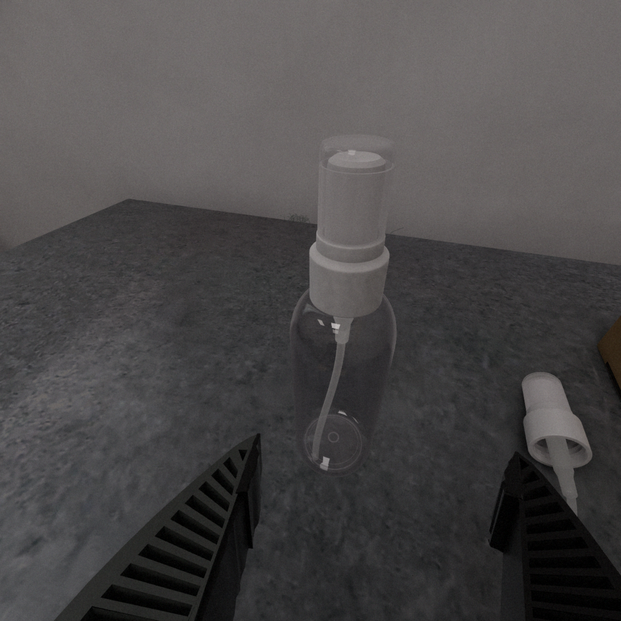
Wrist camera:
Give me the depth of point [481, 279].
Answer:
It's about 28 cm away.
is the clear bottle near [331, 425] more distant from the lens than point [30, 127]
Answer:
No
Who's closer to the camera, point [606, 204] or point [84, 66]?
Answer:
Point [606, 204] is closer to the camera.
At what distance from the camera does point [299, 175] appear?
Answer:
I'd say 35 cm.
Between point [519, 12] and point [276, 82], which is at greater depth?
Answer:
My answer is point [276, 82].
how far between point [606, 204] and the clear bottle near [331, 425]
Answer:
approx 33 cm
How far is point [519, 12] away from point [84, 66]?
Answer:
Around 43 cm.
